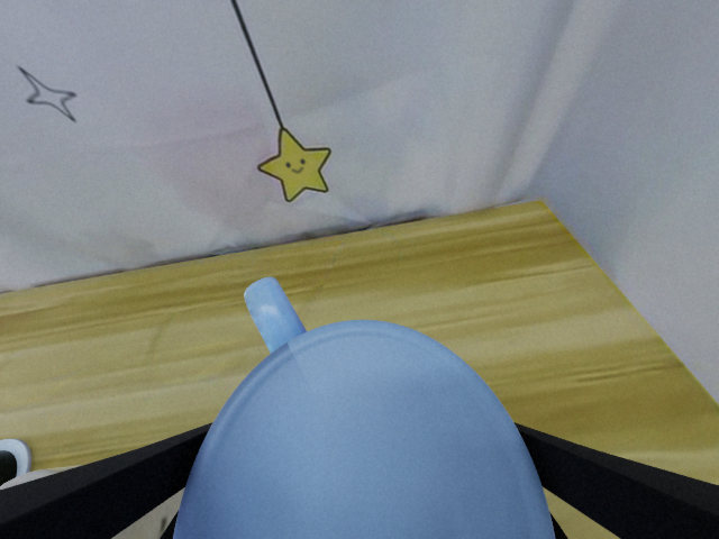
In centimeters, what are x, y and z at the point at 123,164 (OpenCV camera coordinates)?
(-25.4, -11.3, 25.4)

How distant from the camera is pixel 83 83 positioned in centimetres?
20.1

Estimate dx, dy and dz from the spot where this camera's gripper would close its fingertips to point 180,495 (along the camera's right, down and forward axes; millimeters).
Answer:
(-148, 130, 114)

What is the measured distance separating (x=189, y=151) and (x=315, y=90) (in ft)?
0.488

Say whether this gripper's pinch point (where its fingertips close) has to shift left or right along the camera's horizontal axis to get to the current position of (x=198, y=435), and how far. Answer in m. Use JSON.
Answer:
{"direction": "left", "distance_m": 0.040}

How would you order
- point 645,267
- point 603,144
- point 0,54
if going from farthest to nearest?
point 603,144 → point 645,267 → point 0,54

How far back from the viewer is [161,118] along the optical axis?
22.9cm

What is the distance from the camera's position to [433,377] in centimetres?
6.4

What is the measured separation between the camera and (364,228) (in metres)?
0.367

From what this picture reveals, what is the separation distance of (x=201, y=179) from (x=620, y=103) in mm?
483

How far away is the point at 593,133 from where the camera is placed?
29.7cm

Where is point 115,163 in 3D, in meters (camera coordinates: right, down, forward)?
(-0.260, -0.113, 0.253)

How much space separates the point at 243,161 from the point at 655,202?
1.457 ft

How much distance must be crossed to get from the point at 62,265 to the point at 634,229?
0.758 m

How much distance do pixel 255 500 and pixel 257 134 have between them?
0.302m

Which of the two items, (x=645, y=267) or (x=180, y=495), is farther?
(x=645, y=267)

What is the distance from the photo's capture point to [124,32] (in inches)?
7.30

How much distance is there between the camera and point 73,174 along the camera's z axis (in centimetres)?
25.5

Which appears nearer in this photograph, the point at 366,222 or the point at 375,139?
the point at 375,139

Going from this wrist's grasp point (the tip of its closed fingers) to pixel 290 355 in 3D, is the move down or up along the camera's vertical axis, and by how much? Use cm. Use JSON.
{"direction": "up", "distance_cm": 3.1}

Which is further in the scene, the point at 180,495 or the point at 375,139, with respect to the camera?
the point at 375,139

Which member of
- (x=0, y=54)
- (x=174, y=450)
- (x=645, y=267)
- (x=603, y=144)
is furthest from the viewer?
(x=603, y=144)

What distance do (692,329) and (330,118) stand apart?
16.31 inches

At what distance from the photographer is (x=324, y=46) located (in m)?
0.211

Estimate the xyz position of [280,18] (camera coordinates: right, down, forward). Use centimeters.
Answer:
(-6.5, -20.7, 19.6)

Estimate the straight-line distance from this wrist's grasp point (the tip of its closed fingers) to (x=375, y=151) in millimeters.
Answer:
281

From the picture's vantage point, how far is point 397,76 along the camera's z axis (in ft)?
0.744
